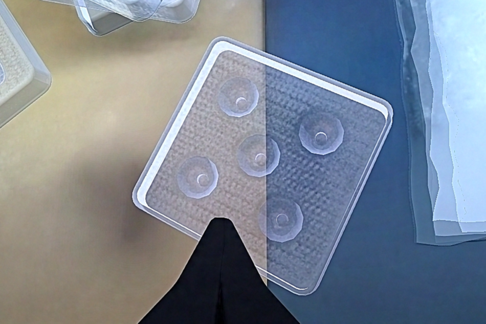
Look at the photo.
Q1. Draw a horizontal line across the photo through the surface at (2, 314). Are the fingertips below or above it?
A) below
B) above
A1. B) above

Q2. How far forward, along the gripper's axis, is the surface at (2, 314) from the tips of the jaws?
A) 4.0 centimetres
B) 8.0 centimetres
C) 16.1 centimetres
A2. B) 8.0 centimetres

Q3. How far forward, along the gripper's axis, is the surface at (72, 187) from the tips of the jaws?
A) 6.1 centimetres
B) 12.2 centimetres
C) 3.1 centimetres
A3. B) 12.2 centimetres

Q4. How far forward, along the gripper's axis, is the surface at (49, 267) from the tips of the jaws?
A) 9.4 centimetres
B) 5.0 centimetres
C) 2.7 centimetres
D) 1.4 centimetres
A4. A) 9.4 centimetres

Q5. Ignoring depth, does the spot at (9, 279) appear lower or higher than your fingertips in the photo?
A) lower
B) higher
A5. A) lower

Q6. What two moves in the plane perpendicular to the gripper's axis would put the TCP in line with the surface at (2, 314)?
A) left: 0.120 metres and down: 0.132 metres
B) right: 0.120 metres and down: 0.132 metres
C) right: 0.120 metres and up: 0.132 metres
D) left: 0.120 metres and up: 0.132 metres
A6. A) left: 0.120 metres and down: 0.132 metres

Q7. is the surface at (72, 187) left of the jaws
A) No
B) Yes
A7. B) Yes

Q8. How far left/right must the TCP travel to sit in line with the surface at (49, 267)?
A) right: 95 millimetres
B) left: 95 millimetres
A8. B) left: 95 millimetres

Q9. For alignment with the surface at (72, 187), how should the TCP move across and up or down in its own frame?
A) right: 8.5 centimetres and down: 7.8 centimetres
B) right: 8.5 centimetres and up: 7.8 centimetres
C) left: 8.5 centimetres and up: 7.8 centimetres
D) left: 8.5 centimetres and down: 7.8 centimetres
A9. D) left: 8.5 centimetres and down: 7.8 centimetres

